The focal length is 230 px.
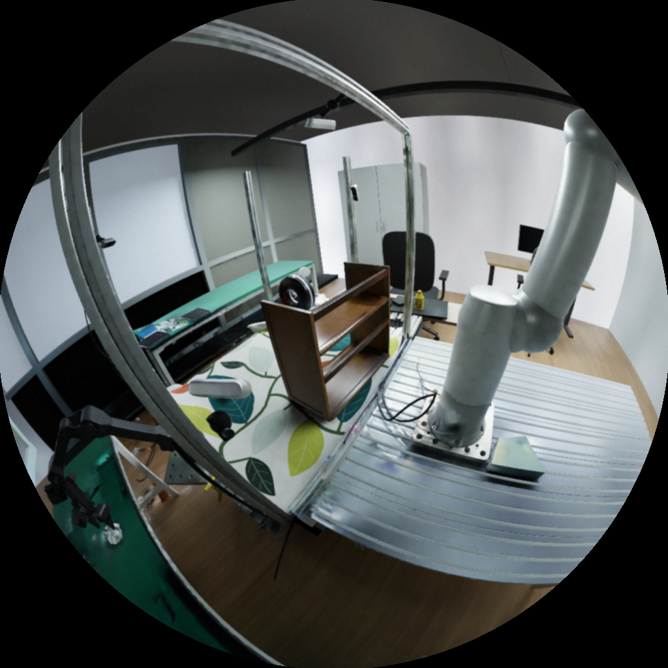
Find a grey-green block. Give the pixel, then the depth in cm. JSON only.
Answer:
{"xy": [512, 456], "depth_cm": 39.2}

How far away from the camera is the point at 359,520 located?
0.38 meters

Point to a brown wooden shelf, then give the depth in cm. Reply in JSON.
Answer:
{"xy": [298, 335], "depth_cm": 58.4}

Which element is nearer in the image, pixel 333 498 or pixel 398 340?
pixel 333 498

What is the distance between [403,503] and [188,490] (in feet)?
4.86

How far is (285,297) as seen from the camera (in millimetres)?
1353

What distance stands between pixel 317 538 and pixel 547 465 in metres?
1.10

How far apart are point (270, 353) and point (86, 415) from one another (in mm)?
845

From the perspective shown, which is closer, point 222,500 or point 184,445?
point 184,445

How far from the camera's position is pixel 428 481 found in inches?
17.23

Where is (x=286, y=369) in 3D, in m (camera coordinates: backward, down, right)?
(-0.719, 0.113, -0.150)

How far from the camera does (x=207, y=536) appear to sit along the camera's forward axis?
83.1 cm

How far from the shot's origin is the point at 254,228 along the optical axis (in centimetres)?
105.7

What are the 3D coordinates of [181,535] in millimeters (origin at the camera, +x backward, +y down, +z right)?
(-798, 1221, -928)

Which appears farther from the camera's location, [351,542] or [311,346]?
[351,542]

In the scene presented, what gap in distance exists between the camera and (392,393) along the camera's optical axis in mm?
703

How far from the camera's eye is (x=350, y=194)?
1022mm

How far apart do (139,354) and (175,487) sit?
1.69 m

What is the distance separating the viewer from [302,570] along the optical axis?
27.98 inches
